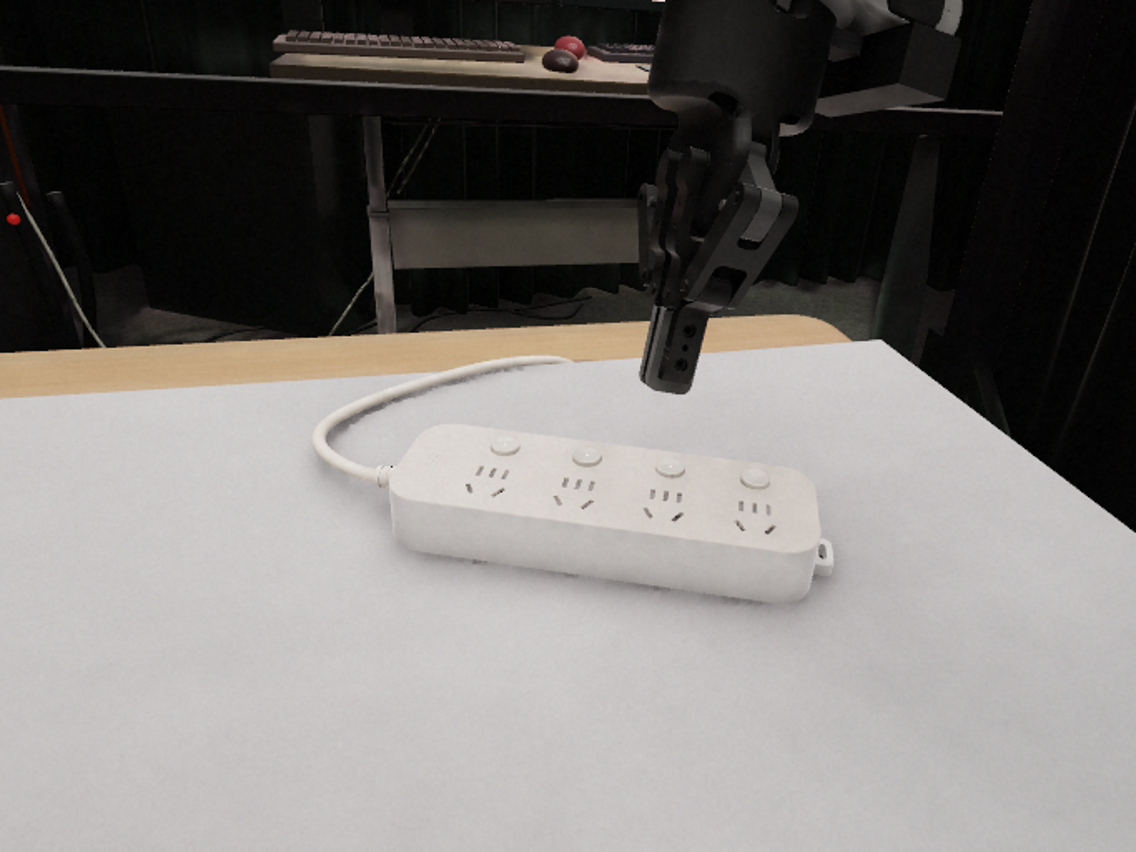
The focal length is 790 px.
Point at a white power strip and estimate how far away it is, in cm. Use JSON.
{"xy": [599, 526], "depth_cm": 35.4}
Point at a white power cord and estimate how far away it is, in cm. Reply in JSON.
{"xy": [336, 460], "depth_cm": 40.9}
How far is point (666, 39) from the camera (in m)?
0.331
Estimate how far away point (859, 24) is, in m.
0.351
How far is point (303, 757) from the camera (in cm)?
27.7
